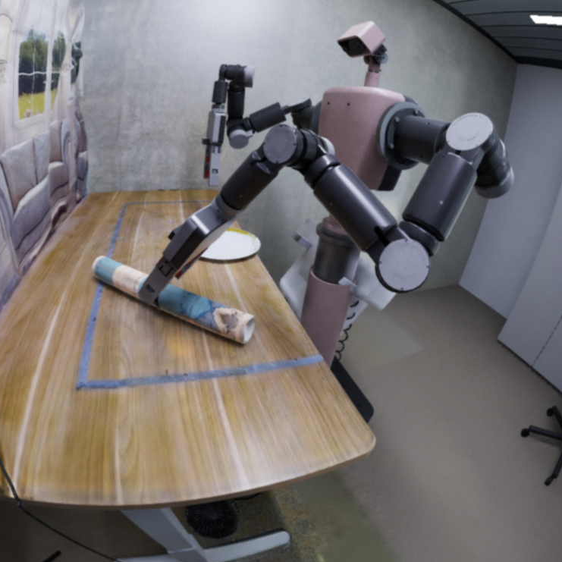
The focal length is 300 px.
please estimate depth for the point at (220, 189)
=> 159.4cm.
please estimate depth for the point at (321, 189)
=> 40.0cm.
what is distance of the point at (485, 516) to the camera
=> 87.4cm.
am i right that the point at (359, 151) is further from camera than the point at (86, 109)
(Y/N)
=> N.
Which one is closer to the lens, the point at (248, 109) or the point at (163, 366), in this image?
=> The point at (163, 366).
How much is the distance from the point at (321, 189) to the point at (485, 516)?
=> 158.4cm.
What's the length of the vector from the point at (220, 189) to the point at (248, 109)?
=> 46.1cm.
